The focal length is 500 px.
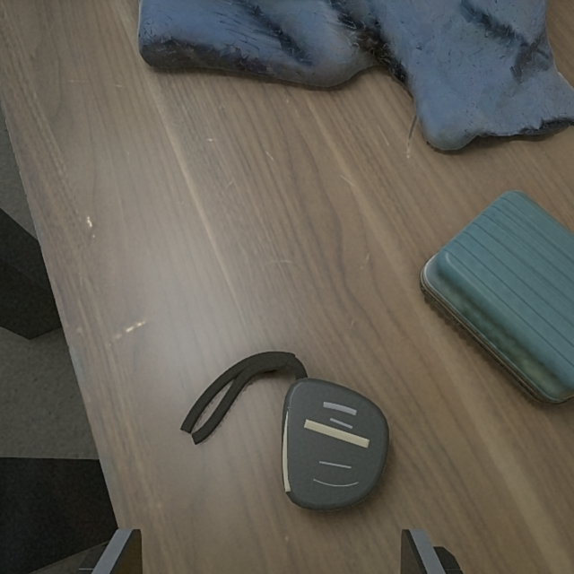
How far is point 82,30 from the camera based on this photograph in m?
0.41

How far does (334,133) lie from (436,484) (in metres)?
0.25

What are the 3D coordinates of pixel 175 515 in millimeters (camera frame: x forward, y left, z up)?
(289, 64, -131)

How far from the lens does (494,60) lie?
13.95 inches

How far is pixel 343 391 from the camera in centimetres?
28.1

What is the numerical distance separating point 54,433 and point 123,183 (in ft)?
3.19

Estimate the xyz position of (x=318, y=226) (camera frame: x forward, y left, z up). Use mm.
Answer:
(348, -22, 42)

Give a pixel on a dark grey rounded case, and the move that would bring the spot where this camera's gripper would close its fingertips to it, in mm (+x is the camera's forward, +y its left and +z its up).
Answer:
(334, 419), offset (105, -31, 15)

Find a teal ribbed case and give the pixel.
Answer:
(525,383)

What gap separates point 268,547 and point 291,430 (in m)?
0.07

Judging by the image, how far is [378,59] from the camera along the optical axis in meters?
0.38

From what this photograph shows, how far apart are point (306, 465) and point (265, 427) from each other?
4.4cm

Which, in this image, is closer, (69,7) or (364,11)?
(364,11)

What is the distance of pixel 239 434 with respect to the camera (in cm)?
30.3

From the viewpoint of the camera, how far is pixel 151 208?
0.35 meters

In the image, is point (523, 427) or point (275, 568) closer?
point (275, 568)

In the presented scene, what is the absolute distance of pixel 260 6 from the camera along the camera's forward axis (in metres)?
0.39

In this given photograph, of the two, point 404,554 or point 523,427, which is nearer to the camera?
point 404,554

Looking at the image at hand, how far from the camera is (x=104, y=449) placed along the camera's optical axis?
30.1 cm
